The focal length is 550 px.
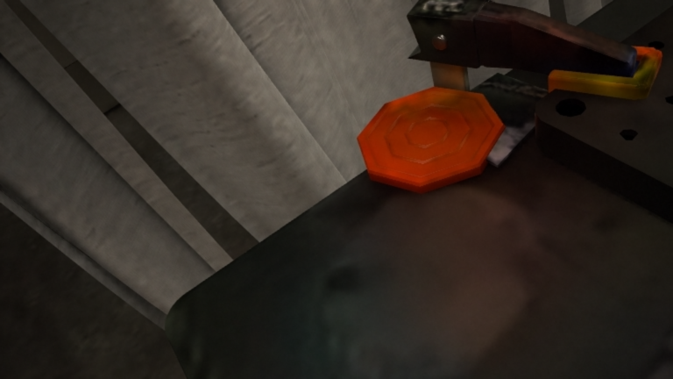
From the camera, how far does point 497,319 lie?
18.6 centimetres

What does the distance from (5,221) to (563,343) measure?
195.8 centimetres

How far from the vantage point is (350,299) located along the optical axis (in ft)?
0.681

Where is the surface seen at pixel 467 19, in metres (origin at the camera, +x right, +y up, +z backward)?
(0.055, 0.071, -0.232)

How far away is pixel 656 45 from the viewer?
233mm

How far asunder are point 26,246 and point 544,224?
1.771 m

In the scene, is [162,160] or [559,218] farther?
[162,160]

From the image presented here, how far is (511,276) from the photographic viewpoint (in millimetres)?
195

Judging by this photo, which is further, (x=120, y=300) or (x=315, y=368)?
(x=120, y=300)

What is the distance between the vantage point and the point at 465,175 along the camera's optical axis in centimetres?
23.2

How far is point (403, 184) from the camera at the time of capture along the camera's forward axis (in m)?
0.237

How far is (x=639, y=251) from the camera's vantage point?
189 millimetres

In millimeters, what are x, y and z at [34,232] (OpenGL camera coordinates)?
(-926, -130, -1692)

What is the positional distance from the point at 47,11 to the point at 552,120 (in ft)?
1.279

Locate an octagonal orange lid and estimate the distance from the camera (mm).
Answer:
(408,157), 245 mm

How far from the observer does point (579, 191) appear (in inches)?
8.38

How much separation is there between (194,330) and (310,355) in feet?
0.170

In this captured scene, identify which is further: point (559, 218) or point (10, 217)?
point (10, 217)
